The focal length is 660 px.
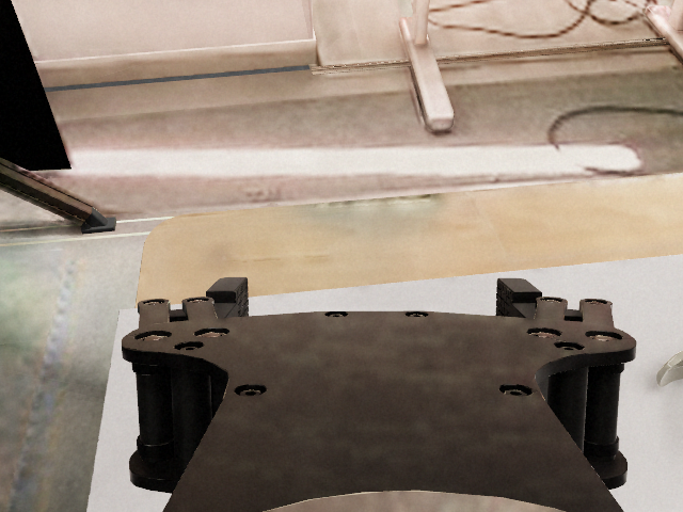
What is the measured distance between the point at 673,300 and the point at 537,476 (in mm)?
391

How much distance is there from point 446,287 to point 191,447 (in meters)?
0.322

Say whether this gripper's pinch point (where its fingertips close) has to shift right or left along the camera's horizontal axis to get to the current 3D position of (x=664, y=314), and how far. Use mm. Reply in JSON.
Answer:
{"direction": "right", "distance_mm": 191}

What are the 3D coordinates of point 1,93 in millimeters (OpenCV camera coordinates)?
(-673, -322, 1330)

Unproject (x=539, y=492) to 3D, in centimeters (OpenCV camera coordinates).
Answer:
(1.9, 2.3, 6.4)

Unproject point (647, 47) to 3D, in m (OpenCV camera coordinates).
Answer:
(0.858, -0.586, 1.830)

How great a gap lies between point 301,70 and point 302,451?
5.787ft

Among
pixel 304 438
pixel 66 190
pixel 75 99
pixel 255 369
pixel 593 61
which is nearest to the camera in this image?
pixel 304 438

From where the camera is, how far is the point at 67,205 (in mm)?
1287

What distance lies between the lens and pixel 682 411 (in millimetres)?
357

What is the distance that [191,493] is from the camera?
0.065m

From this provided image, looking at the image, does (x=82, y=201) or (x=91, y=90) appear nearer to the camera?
(x=82, y=201)

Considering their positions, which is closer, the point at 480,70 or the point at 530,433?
the point at 530,433

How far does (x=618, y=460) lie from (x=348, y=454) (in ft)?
0.225

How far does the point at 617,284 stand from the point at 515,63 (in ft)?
4.892

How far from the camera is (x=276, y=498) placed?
0.210ft

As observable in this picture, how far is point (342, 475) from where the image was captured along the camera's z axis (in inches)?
2.69

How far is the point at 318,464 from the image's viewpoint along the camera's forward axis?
0.232 ft

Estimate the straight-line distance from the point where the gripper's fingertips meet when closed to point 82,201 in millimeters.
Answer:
1249

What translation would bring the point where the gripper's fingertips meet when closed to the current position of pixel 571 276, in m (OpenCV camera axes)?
(0.141, -0.002, 0.239)

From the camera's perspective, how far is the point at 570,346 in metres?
0.113

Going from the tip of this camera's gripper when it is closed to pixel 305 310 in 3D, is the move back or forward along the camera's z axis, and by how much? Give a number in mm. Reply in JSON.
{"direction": "forward", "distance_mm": 225}

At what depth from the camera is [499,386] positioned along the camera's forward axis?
9.3 cm

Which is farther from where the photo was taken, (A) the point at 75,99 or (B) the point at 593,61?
(B) the point at 593,61

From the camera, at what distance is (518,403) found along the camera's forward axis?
3.40 inches

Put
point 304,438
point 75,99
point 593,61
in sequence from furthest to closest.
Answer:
point 593,61 > point 75,99 > point 304,438
